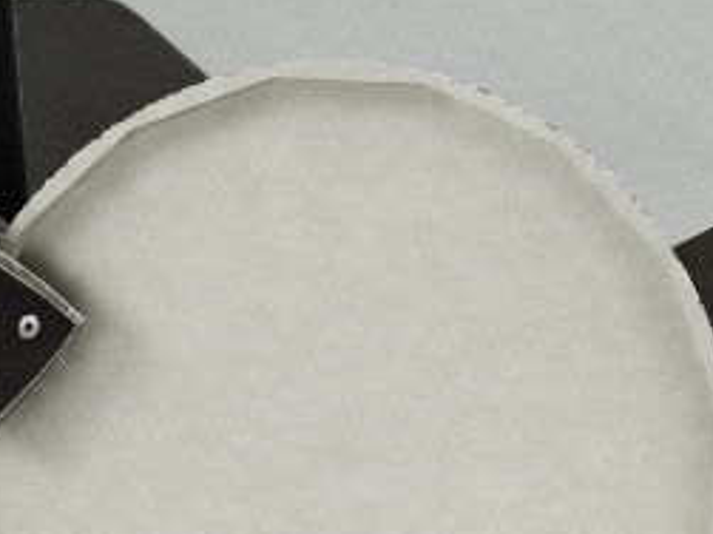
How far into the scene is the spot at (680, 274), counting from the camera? 36.9 centimeters
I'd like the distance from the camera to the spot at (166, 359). 38.9 centimeters
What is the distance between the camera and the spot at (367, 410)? 38.3 centimeters
